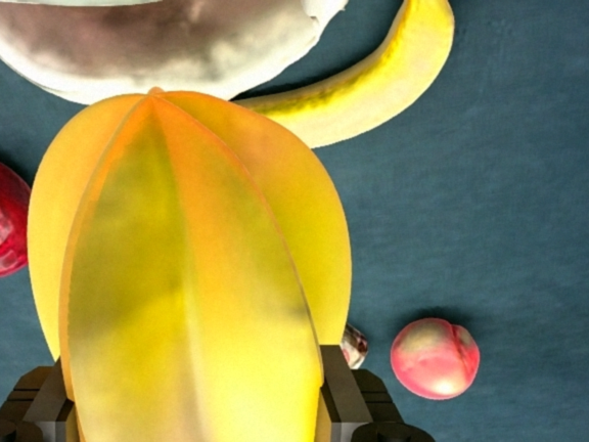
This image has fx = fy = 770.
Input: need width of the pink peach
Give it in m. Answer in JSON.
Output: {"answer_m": 0.072}
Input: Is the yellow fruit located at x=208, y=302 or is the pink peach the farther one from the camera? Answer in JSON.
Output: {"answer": "pink peach"}
